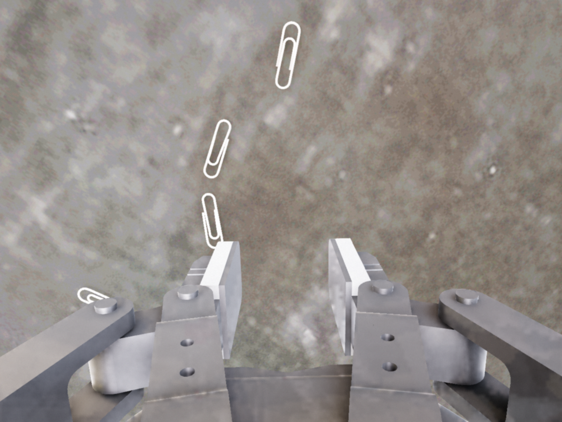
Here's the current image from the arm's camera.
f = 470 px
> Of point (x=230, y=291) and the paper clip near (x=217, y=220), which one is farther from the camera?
paper clip near (x=217, y=220)
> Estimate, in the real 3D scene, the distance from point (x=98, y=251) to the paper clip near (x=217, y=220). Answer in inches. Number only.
2.6
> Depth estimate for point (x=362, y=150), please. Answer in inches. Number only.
8.9
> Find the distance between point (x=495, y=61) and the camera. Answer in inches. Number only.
8.4
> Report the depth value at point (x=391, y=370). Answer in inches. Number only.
3.1
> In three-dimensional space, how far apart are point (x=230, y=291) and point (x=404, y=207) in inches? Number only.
5.0
